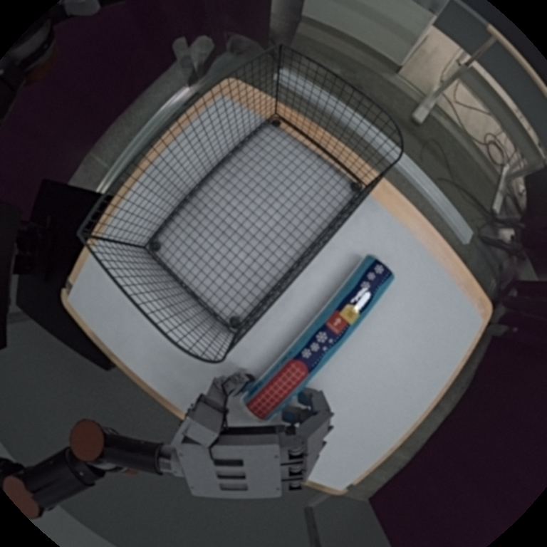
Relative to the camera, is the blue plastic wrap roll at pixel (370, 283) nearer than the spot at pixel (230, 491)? No.
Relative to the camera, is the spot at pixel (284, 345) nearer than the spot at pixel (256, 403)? No.
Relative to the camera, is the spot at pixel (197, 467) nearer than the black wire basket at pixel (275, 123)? Yes.
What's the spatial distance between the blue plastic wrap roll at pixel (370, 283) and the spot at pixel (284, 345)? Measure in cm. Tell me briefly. It's about 16.0 centimeters.
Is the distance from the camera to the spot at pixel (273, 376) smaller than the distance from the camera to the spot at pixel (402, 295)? Yes.
